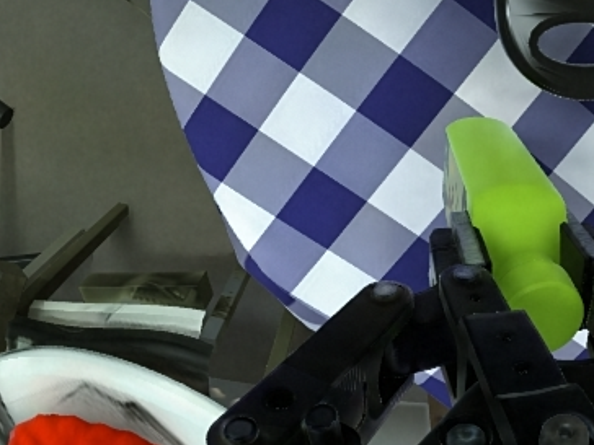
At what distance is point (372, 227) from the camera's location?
349 mm

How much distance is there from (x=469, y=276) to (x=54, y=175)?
1.358 m

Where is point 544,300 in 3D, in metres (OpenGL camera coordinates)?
(0.055, -0.019, -0.115)

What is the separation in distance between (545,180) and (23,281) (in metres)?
0.847

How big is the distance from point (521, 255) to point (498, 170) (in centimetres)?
3.4

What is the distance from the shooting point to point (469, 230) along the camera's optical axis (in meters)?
0.141

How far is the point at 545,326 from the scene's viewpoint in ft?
0.386

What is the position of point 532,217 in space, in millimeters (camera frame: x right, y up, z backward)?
(62, 1, -136)

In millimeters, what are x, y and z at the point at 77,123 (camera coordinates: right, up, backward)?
(-530, 225, -1232)

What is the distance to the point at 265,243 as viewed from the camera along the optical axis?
366 millimetres

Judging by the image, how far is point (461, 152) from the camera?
0.180m

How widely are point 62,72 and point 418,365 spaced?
1277 millimetres

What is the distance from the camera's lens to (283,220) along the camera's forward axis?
35.7 cm

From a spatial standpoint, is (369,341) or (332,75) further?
(332,75)

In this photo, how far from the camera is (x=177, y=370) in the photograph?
0.766 metres

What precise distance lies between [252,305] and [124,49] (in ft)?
2.216

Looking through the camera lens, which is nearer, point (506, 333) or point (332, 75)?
point (506, 333)

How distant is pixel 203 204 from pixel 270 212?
92.9 cm

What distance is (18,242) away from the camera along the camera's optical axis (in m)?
1.405

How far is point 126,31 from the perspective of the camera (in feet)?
3.694
